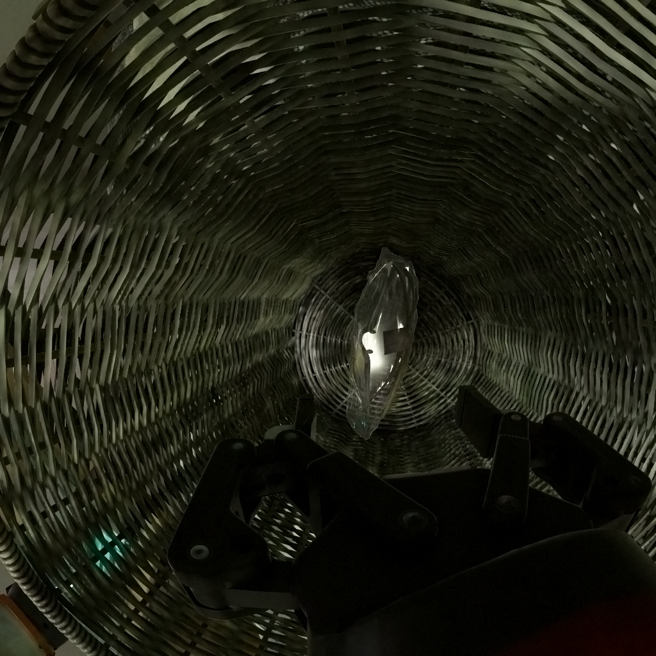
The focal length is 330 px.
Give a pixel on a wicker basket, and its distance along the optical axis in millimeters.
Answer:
[497, 284], 219 millimeters

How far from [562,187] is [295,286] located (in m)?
0.203

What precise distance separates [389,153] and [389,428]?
0.821 feet

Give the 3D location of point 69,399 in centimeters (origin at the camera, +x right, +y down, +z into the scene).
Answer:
(-9.5, 2.6, 9.2)

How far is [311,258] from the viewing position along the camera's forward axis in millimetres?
238

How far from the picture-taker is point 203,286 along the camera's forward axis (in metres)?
0.153

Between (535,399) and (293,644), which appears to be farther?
(535,399)

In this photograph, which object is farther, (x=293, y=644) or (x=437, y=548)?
(x=293, y=644)

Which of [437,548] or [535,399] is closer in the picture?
[437,548]

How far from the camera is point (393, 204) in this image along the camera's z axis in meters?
0.183

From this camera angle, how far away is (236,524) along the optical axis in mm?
69

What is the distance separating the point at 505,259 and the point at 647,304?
10.4cm

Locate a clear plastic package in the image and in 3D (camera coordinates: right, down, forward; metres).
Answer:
[389,289], at (0.047, -0.030, 0.247)

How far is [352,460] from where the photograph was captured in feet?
0.294

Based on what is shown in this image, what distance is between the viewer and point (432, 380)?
29.2cm

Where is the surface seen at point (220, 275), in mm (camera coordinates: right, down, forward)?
(-54, -27, 157)

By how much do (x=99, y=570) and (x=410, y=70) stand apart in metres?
0.215

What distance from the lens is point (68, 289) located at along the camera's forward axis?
0.079m

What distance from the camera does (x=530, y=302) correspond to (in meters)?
0.188
